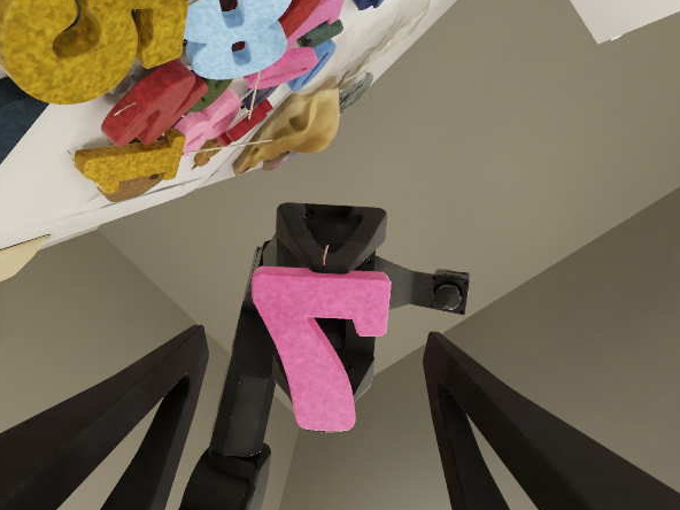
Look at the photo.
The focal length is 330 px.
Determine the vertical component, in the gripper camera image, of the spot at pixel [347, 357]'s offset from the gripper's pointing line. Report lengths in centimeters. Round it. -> 9 cm down
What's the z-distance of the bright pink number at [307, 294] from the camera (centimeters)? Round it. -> 14 cm
